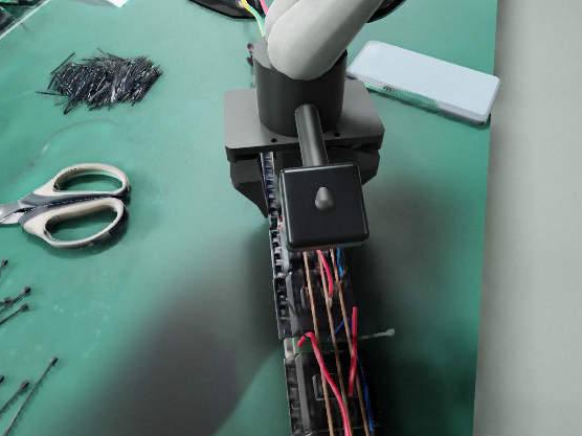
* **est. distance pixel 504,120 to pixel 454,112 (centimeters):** 123.6
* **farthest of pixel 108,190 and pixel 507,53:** pixel 507,53
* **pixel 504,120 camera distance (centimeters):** 147.2
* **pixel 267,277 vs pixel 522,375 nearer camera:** pixel 267,277
